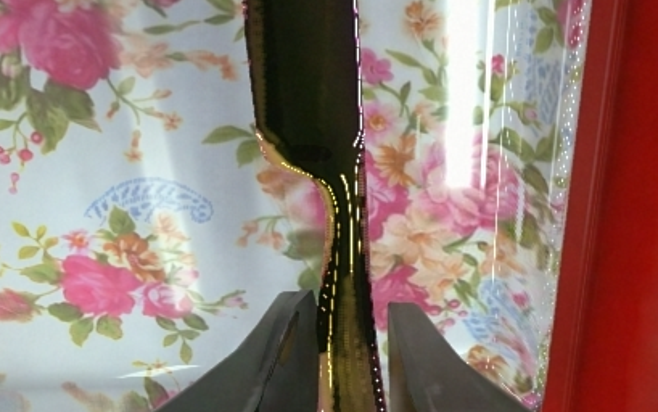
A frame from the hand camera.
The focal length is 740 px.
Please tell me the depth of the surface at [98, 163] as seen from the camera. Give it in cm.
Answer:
21.6 cm
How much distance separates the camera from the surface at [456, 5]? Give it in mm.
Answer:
186 mm
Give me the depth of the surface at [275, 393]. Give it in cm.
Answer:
10.3 cm
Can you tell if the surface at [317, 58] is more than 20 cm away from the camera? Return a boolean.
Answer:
false
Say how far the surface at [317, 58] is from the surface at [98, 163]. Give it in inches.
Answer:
4.4 in
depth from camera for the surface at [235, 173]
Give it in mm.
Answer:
215 mm
